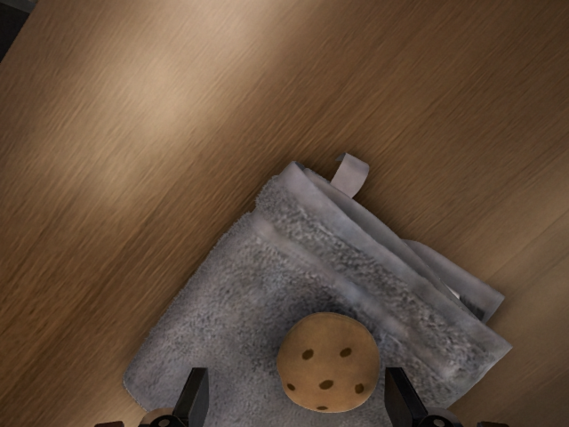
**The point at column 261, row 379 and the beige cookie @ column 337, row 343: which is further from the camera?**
It would be the point at column 261, row 379.

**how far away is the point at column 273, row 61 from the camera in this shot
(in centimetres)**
Maybe 18.8 centimetres.

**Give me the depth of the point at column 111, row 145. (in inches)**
Around 7.9 inches.

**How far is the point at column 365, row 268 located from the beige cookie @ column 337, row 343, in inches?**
That's roughly 1.7 inches.

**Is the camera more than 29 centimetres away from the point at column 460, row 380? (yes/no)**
no

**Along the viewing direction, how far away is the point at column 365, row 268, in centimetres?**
19.7 centimetres from the camera.

